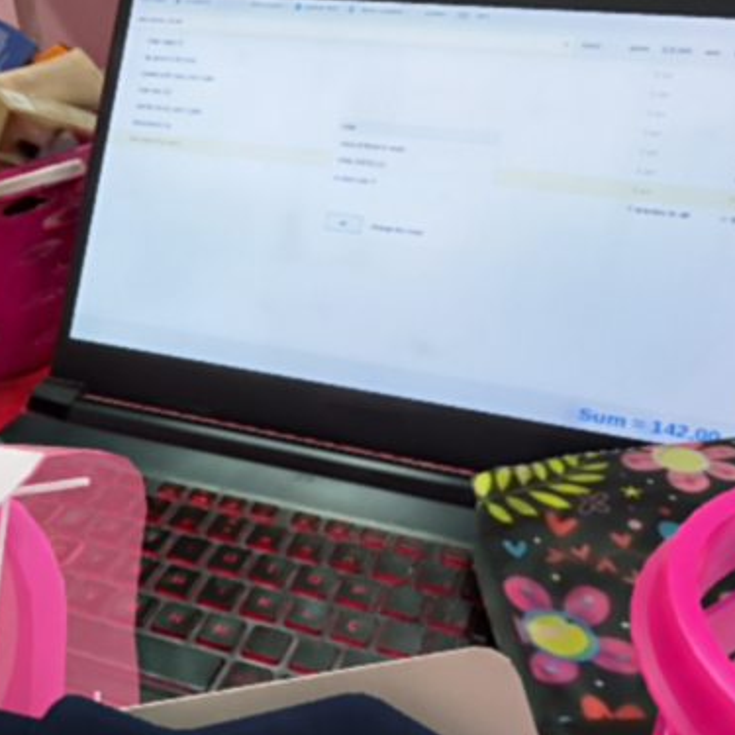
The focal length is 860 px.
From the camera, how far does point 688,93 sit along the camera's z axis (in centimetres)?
40.2

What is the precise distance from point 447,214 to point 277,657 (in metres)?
0.225

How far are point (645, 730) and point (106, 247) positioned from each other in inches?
14.00

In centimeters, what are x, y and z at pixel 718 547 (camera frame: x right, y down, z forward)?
(7.3, 3.8, 17.9)

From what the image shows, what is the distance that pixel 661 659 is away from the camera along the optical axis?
153mm

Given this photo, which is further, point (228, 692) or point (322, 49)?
point (322, 49)

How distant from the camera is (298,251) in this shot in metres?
0.442

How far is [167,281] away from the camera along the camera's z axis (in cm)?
46.0

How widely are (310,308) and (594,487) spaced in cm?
17.1

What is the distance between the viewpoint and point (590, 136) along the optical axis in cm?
41.1

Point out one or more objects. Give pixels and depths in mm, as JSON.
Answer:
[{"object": "small tan box", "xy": [24, 116], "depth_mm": 463}, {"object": "pink basket", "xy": [14, 234], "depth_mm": 485}]

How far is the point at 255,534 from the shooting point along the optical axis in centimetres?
36.9

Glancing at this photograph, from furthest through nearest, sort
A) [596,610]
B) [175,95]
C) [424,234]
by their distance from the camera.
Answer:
[175,95] → [424,234] → [596,610]

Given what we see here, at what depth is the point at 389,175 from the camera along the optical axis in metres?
0.434

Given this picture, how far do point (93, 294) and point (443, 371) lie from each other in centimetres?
19.8

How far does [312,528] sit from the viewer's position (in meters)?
0.374

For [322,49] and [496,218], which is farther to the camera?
[322,49]

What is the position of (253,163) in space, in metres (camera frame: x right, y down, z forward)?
(-0.059, -0.105, 0.454)
